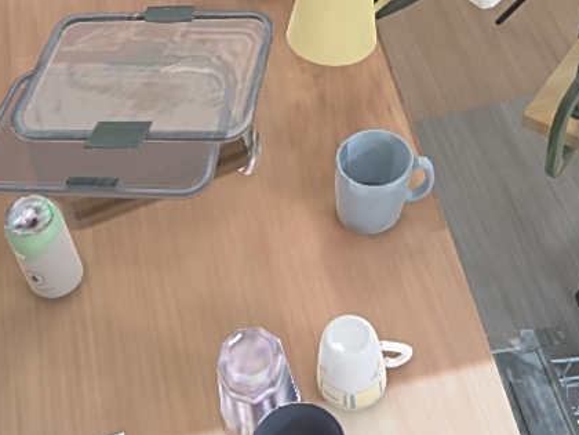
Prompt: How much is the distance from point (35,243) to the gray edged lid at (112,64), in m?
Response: That's roughly 0.30 metres.

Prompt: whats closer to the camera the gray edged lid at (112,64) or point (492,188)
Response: The gray edged lid at (112,64), I think.

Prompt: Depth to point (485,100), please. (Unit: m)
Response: Roughly 2.57 metres.

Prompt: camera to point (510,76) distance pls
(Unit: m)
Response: It's 2.61 metres away.

